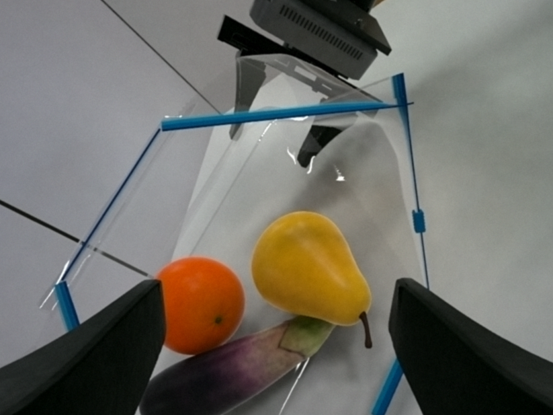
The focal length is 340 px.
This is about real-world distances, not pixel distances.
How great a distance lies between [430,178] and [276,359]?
0.599 feet

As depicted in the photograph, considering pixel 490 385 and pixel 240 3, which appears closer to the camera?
pixel 490 385

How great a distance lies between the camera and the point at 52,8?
510 millimetres

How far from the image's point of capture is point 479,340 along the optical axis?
74 millimetres

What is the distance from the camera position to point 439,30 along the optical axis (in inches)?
15.00

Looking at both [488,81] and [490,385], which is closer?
[490,385]

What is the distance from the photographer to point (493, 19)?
33.3 centimetres

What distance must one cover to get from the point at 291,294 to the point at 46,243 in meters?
0.303

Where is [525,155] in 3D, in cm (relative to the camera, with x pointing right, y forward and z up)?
(17.4, 23.0, 3.6)

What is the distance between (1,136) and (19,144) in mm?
16

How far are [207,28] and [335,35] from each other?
1.846ft

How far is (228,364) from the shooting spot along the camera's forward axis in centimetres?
23.1

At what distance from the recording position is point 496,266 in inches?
7.92

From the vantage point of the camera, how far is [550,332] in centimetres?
16.6

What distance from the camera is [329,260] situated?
0.207 metres

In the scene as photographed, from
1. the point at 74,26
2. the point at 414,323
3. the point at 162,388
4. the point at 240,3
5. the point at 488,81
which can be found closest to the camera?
the point at 414,323

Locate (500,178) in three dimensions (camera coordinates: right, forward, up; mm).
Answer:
(158, 232, 20)
